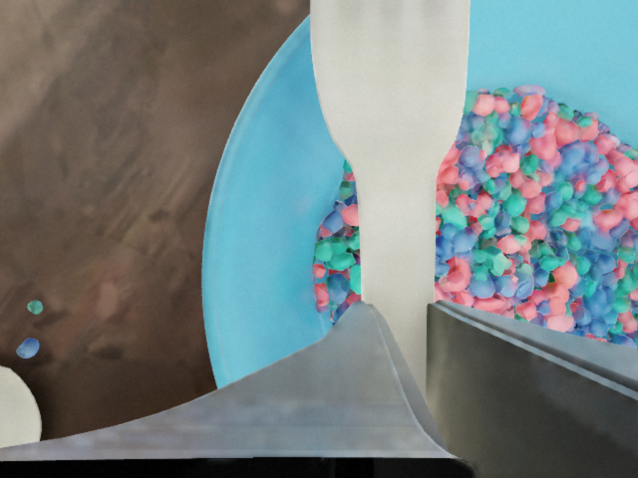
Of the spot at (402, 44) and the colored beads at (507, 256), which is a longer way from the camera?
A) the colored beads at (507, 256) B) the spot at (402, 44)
A
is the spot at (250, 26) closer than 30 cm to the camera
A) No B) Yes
B
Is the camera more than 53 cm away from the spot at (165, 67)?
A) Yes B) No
B
